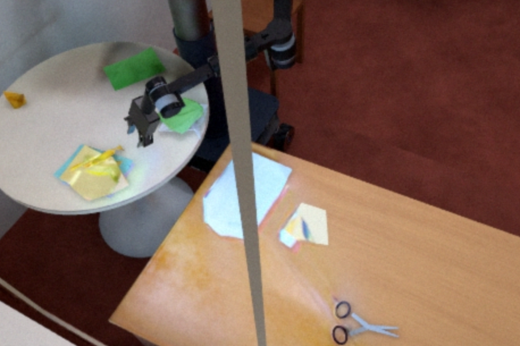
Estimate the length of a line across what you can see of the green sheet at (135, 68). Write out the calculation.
Physical span: about 21.2 cm
Endpoints: (109, 80), (158, 58)
Span in the image = sqrt((158 - 109)^2 + (80 - 58)^2) = 54 px
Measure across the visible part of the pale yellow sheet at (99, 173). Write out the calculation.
Physical span: about 16.2 cm
Endpoints: (82, 196), (112, 157)
Span in the image = sqrt((112 - 82)^2 + (196 - 157)^2) = 49 px
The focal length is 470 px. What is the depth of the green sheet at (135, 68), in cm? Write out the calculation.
Distance from the camera = focal length * physical span / span in the image = 470 * 21.2 / 54 = 184.5 cm
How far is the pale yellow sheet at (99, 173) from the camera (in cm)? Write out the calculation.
Distance from the camera = focal length * physical span / span in the image = 470 * 16.2 / 49 = 155.4 cm
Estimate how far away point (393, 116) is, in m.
2.666
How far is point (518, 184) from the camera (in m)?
2.397
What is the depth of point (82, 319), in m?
2.034
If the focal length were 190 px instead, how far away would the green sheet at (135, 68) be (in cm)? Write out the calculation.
Distance from the camera = focal length * physical span / span in the image = 190 * 21.2 / 54 = 74.6 cm
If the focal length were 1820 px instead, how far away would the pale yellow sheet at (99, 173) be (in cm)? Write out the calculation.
Distance from the camera = focal length * physical span / span in the image = 1820 * 16.2 / 49 = 601.7 cm
